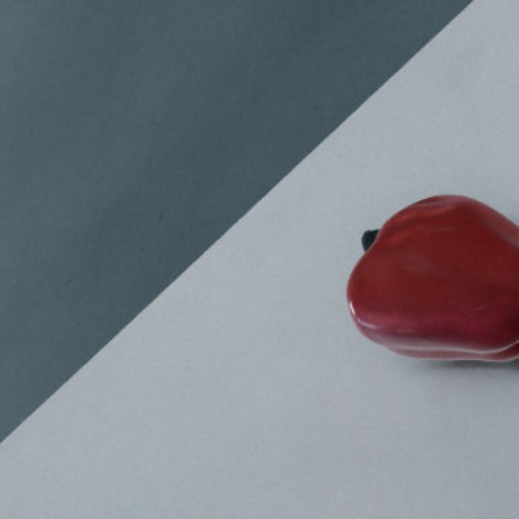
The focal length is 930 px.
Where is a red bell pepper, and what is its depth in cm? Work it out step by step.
Position in the image: (436, 289)
Endpoints: (418, 358), (493, 208)
Size in pixels = √((493 − 418)² + (358 − 208)²) = 168 px
True size ≈ 6.2 cm
Depth = focal length × true size / size in pixels = 930 × 6.2 / 168 = 34.3 cm
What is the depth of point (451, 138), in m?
0.423
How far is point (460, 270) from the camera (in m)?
0.315
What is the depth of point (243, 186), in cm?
184.7
